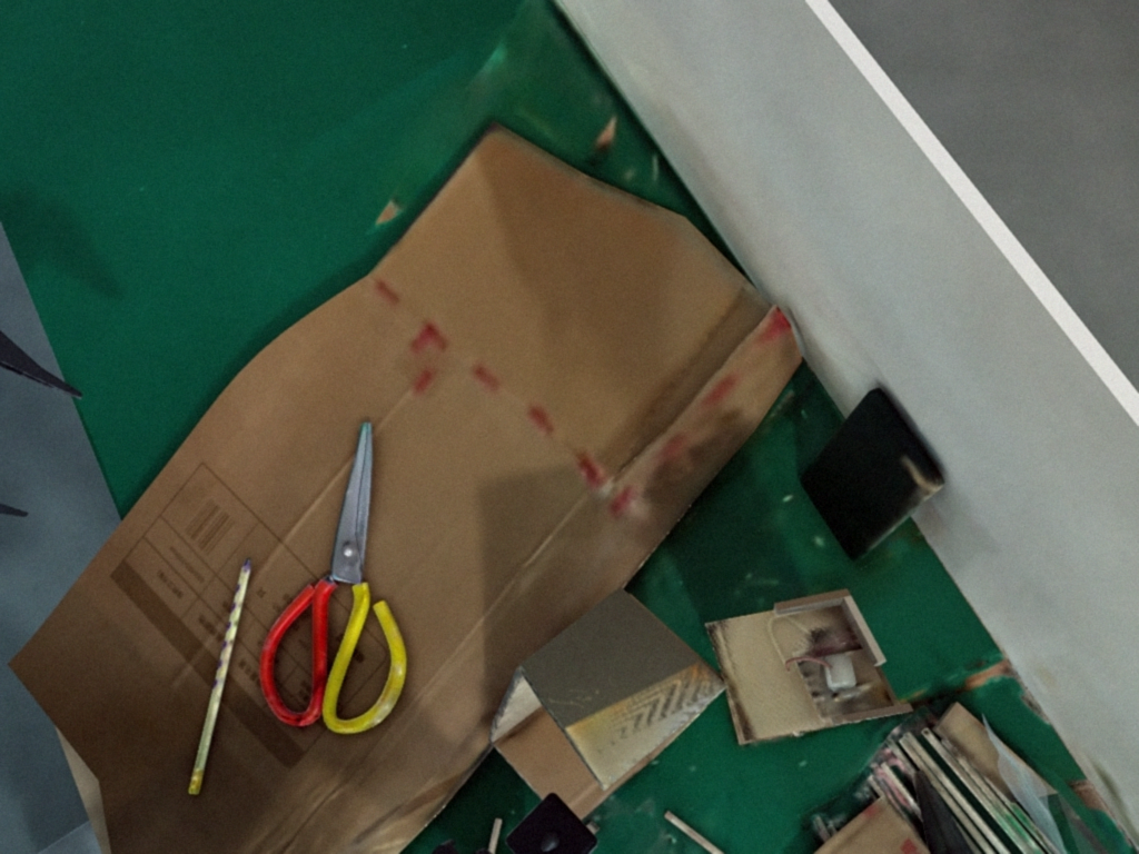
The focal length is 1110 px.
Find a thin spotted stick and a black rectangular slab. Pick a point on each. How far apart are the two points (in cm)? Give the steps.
Thin spotted stick: at (213, 707), depth: about 85.9 cm
Black rectangular slab: at (854, 472), depth: about 79.4 cm
Difference in the image plane: about 51.5 cm
Depth difference = 85.9 - 79.4 = 6.5 cm
Distance = sqrt(difference in the image plane^2 + depth difference^2) = sqrt(51.5^2 + 6.5^2) = 51.9 cm
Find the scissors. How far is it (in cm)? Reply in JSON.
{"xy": [350, 530], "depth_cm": 86.7}
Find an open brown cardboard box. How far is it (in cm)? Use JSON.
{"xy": [629, 709], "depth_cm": 63.3}
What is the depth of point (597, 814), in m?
0.83
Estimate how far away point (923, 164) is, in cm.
48.6
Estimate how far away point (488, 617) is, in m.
0.84
